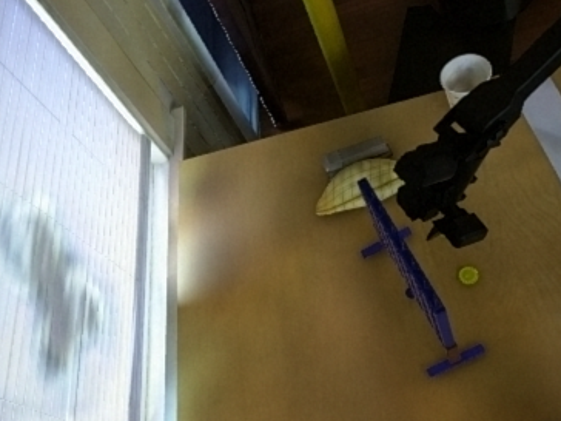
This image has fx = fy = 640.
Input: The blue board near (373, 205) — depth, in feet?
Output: 3.4
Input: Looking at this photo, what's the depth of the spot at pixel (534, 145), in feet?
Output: 4.1
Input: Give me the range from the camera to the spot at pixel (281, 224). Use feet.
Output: 4.4
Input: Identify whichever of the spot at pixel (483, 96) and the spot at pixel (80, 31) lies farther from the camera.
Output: spot at pixel (80, 31)
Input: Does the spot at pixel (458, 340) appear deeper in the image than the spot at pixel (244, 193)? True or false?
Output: false
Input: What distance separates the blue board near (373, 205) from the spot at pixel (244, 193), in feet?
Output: 1.4
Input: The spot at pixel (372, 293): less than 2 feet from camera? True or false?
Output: false
